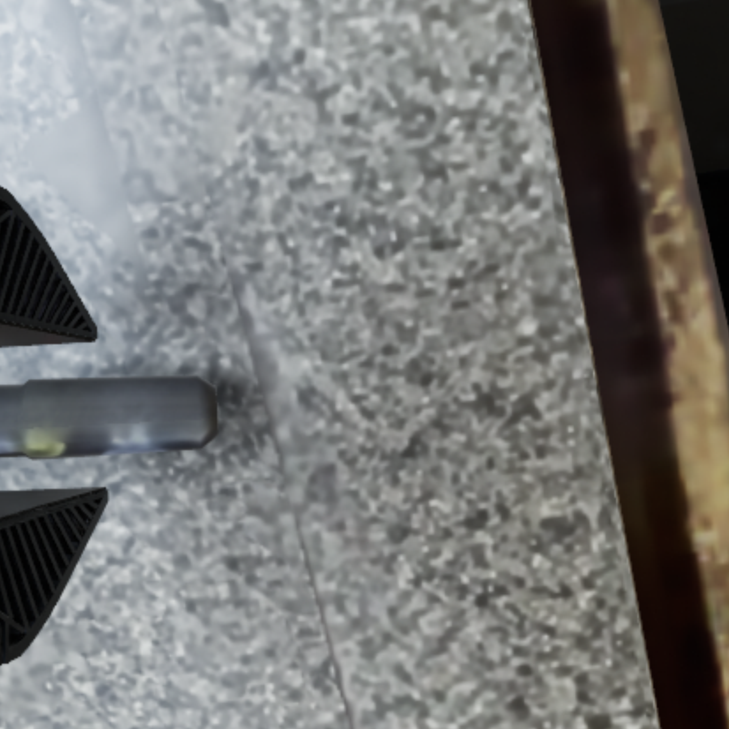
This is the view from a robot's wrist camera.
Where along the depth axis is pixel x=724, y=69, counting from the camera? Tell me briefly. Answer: I'd say 909 millimeters.
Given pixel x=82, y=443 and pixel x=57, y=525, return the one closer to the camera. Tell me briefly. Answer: Pixel x=57, y=525 is closer to the camera.
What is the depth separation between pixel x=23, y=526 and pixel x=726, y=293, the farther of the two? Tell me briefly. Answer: Approximately 677 millimeters.
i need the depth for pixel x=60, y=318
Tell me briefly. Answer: Pixel x=60, y=318 sits about 177 millimeters away.
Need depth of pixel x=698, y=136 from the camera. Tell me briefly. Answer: That's 922 millimeters.
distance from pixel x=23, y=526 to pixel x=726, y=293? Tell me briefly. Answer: My estimate is 803 millimeters.
